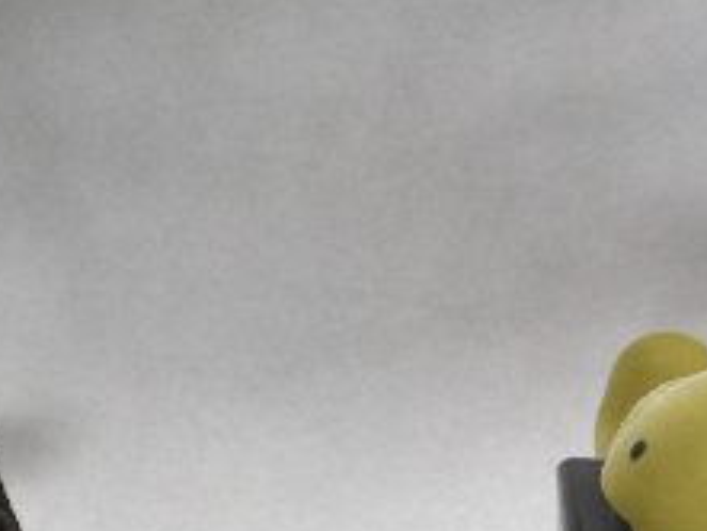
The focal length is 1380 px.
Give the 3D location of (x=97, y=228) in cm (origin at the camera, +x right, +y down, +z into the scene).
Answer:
(-6.9, -1.0, 37.8)

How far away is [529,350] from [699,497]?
0.235 m

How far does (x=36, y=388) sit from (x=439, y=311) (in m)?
0.116

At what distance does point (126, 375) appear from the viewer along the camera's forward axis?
388 millimetres

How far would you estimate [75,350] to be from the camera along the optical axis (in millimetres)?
387

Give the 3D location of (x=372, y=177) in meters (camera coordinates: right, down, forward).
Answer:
(0.005, -0.023, 0.367)

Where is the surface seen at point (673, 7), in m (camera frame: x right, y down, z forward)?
(0.081, -0.065, 0.348)

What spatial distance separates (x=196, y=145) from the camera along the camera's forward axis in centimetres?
36.9

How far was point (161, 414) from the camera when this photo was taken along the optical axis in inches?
15.36

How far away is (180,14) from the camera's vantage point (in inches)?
14.19

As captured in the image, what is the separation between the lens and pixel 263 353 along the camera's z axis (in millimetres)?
383

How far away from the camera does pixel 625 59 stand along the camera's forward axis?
353mm

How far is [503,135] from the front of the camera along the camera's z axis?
361 mm

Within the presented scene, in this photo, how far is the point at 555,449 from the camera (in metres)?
0.382
